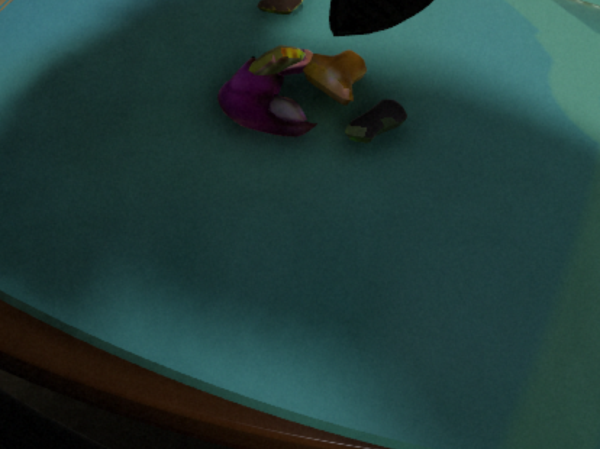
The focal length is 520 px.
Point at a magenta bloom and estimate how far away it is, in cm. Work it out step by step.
Position in the image: (260, 94)
Edge pixels: (234, 73), (296, 135)
Size in pixels = √((296 − 234)² + (135 − 73)²) = 88 px
Real size ≈ 2.4 cm
Distance from the camera = focal length × real size ÷ size in pixels = 520 × 2.4 ÷ 88 = 14.2 cm
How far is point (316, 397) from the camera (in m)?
0.09
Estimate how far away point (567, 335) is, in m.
0.11
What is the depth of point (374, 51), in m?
0.17
